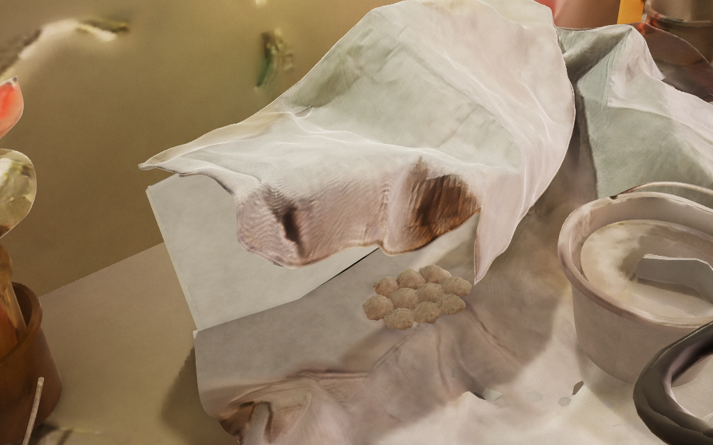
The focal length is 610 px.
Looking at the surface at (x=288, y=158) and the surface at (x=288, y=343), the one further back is the surface at (x=288, y=343).
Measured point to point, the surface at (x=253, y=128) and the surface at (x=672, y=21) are 1.171 m apart.
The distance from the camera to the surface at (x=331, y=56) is 0.900 m.
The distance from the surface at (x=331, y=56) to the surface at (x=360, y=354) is 0.466 m.
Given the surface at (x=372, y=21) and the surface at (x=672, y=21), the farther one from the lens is the surface at (x=672, y=21).
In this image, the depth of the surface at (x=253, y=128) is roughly 0.849 m.
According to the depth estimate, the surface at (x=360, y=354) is 0.975 m from the camera.
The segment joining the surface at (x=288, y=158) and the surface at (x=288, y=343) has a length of 0.407 m.
